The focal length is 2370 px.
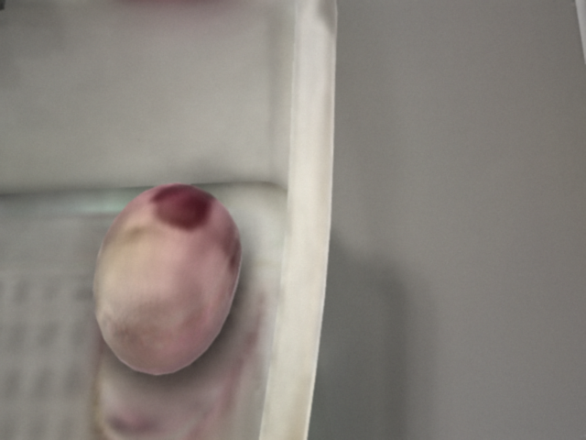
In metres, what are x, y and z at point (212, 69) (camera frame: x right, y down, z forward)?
(-0.020, -0.037, 0.584)

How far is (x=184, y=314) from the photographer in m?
0.560

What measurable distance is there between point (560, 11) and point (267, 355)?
0.126 meters

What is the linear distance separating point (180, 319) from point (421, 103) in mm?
101

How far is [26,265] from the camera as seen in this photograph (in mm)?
612

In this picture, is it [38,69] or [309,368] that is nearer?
[309,368]

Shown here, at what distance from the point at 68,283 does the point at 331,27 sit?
0.107 meters

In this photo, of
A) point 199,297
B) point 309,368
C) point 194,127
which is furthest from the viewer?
point 194,127

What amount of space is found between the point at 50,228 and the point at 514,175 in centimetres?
12.1

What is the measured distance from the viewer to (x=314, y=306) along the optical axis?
19.92 inches

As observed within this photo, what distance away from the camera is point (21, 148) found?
613 mm

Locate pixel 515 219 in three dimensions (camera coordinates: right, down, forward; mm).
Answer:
(56, 0, 594)

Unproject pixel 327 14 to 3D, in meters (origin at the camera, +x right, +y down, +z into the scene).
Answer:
(0.008, -0.048, 0.550)

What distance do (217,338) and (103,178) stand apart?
0.059 metres

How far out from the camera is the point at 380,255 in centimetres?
59.6

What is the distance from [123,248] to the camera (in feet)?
1.860

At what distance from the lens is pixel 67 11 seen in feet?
1.888

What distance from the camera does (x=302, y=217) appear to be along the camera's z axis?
1.700 ft

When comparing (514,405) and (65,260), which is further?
(65,260)

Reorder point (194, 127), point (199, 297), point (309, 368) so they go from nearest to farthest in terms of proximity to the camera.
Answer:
point (309, 368)
point (199, 297)
point (194, 127)

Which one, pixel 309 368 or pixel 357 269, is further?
pixel 357 269

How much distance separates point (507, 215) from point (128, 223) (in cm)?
9.7

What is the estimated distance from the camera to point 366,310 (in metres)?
0.588
